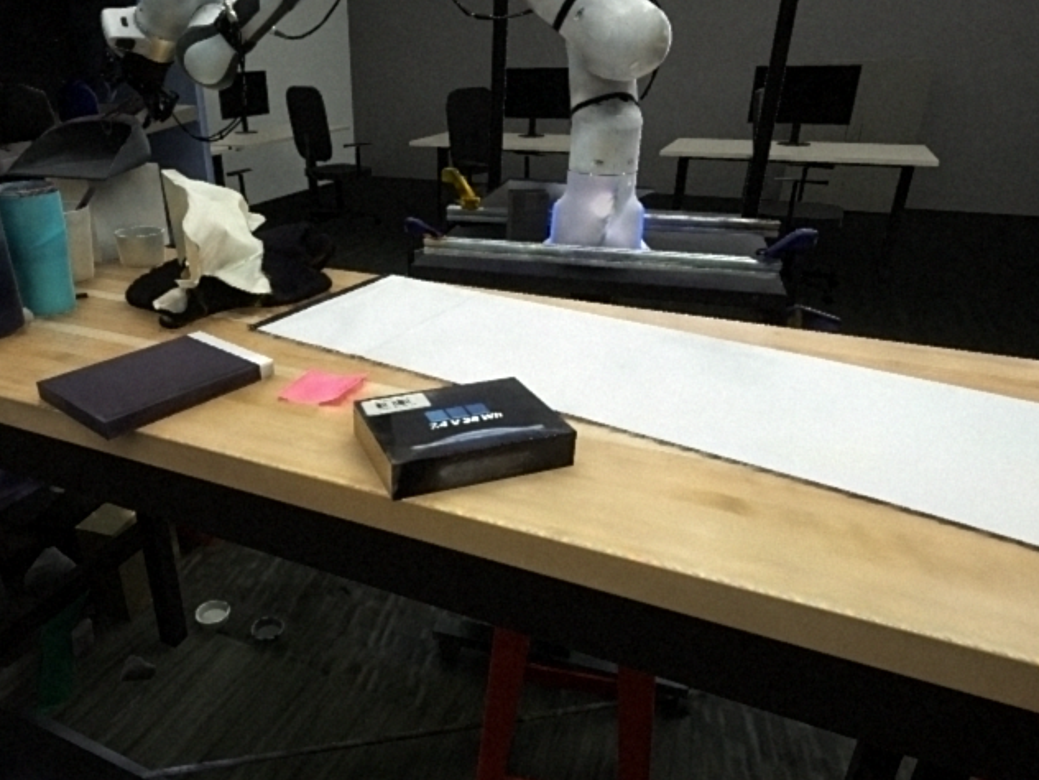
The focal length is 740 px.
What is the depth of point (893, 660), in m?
0.499
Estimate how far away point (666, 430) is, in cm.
72.9
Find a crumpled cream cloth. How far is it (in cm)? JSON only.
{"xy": [232, 250], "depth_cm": 106.6}
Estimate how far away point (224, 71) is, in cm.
118.7
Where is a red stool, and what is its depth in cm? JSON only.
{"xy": [502, 711], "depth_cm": 118.6}
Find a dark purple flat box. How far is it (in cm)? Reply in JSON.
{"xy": [219, 371], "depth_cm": 83.5}
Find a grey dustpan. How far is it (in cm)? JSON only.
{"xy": [102, 143], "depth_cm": 141.6}
